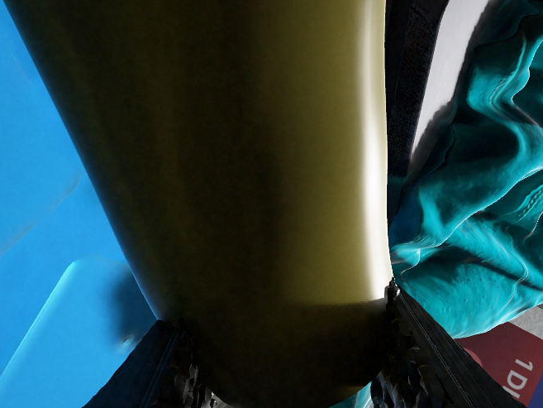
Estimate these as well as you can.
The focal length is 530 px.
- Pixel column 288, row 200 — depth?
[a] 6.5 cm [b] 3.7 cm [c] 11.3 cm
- a
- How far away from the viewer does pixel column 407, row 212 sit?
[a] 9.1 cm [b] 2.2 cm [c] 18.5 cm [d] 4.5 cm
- c
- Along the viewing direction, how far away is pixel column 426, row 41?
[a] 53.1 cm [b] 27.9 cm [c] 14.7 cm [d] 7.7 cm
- c
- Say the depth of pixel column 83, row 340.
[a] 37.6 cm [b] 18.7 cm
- b
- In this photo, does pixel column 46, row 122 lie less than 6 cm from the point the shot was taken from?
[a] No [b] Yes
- a
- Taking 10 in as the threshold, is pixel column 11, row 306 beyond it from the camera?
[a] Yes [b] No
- b
